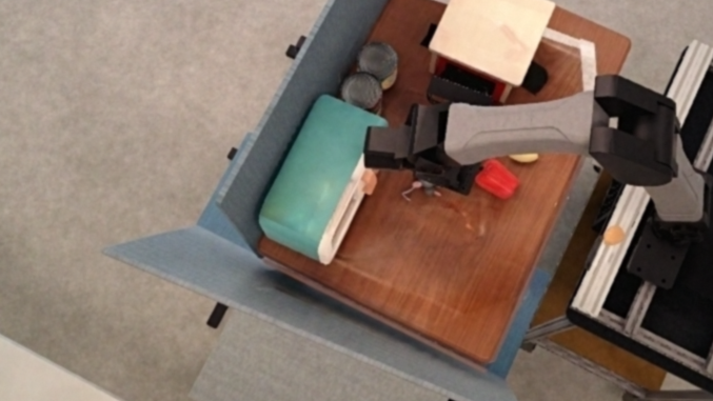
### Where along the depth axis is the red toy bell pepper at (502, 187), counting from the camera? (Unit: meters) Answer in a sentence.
The distance from the camera to the red toy bell pepper at (502, 187) is 1.21 m.

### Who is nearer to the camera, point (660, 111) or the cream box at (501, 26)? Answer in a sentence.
Between point (660, 111) and the cream box at (501, 26), the lens is nearest to point (660, 111).

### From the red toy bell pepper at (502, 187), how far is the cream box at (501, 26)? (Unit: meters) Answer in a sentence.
Going straight from the red toy bell pepper at (502, 187) to the cream box at (501, 26) covers 0.25 m.

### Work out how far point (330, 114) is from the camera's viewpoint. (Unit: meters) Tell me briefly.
In camera coordinates, point (330, 114) has a depth of 1.12 m.

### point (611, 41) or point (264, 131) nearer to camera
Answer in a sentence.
Between point (611, 41) and point (264, 131), the one that comes first in depth is point (264, 131).

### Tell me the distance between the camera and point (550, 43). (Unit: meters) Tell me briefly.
Point (550, 43) is at a depth of 1.30 m.

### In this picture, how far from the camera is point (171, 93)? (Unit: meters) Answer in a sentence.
Relative to the camera, point (171, 93) sits at a depth of 2.01 m.

